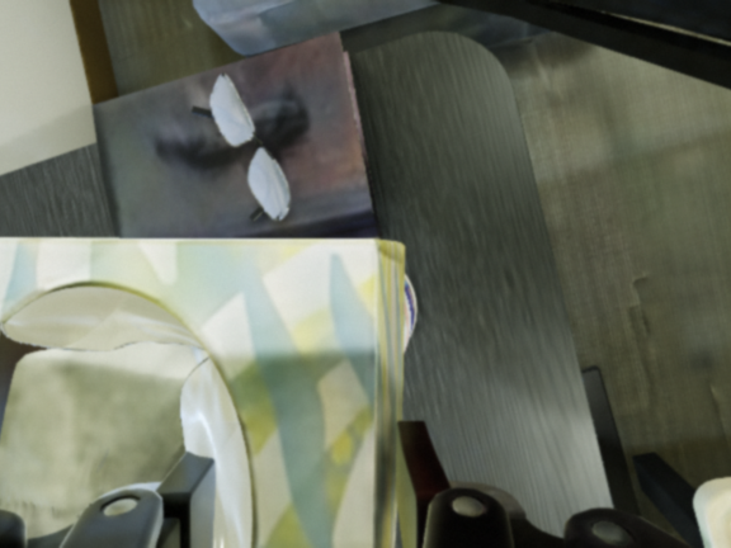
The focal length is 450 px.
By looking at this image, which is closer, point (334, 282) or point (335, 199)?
point (334, 282)

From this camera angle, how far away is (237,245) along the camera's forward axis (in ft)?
0.279

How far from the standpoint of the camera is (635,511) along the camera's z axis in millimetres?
987

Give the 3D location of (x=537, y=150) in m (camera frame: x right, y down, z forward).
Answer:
(0.407, -0.294, 1.076)

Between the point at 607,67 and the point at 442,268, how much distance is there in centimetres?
92.3

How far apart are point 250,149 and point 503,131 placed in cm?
22.0

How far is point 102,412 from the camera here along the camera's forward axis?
94mm

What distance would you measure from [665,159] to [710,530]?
910 mm

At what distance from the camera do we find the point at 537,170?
1079 millimetres

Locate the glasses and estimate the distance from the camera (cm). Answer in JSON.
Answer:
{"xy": [268, 173], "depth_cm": 35.9}

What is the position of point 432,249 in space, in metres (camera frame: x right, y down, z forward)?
(0.060, -0.023, 0.411)

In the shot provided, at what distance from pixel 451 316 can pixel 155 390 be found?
13.00 inches

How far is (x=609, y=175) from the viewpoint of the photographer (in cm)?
105.3

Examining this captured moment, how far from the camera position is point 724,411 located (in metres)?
1.039

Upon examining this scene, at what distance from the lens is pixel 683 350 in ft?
3.432

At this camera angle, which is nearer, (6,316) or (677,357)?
(6,316)

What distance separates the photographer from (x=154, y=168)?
0.396 meters

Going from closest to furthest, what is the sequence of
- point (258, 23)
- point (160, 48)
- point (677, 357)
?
point (258, 23)
point (677, 357)
point (160, 48)
